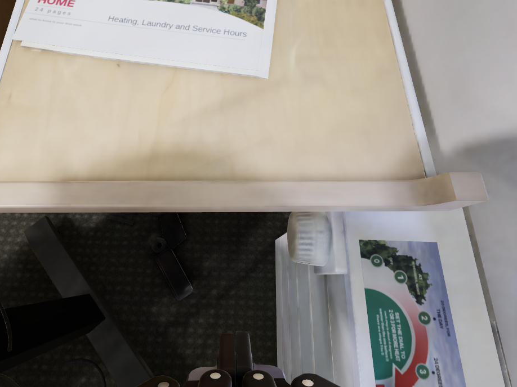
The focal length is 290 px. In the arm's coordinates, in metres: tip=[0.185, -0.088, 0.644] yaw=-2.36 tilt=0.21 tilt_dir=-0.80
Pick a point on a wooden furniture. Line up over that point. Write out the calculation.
Wooden furniture: at (313, 151)
Going straight down, the gripper lands at: (229, 283)
Offset right in the picture ~ 0.062 m
Offset up in the picture ~ 0.126 m
Picture right, in the arm's axes = (cos(yaw), sin(yaw)) = (cos(-2.36), sin(-2.36)) = (-0.710, -0.704)
Picture up, in the arm's axes = (-sin(yaw), cos(yaw)) = (0.704, -0.710)
Move = offset right * picture right + offset up * picture up = 0.062 * (-0.710, -0.704) + 0.126 * (0.704, -0.710) = (0.045, -0.133) m
New position = tip + move = (0.185, -0.088) + (0.045, -0.133) = (0.230, -0.221) m
Distance to move = sqrt(0.045**2 + (-0.133)**2) = 0.140 m
Lined up to begin with (within 0.02 m)? 0.140 >= 0.02, so no
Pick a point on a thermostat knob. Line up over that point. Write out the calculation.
Thermostat knob: at (316, 235)
Going straight down, the gripper lands at: (229, 283)
Offset right in the picture ~ 0.087 m
Offset up in the picture ~ 0.073 m
Picture right, in the arm's axes = (cos(yaw), sin(yaw)) = (cos(-2.36), sin(-2.36)) = (-0.710, -0.704)
Picture up, in the arm's axes = (-sin(yaw), cos(yaw)) = (0.704, -0.710)
Move = offset right * picture right + offset up * picture up = 0.087 * (-0.710, -0.704) + 0.073 * (0.704, -0.710) = (-0.010, -0.113) m
New position = tip + move = (0.185, -0.088) + (-0.010, -0.113) = (0.175, -0.201) m
Distance to move = sqrt((-0.010)**2 + (-0.113)**2) = 0.113 m
Lined up to begin with (within 0.02 m)? 0.113 >= 0.02, so no
